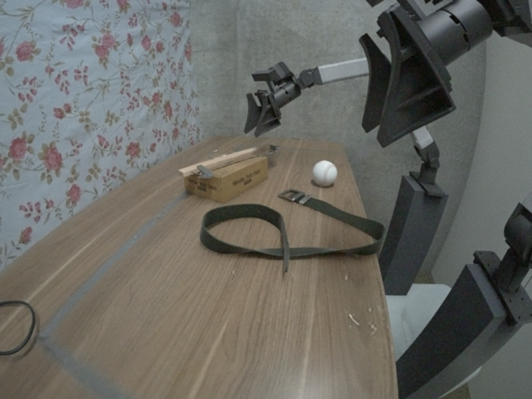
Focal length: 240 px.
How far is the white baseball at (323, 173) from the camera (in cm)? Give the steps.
True span ~ 6.8 cm
Opposite edges: (315, 182), (333, 164)
Apparent span = sqrt((333 - 315)**2 + (182 - 164)**2) = 25 px
Distance from the camera = focal length * true span / apparent span = 240 * 6.8 / 25 = 65.3 cm
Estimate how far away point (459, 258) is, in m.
1.075
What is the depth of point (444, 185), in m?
1.137
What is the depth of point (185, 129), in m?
1.090
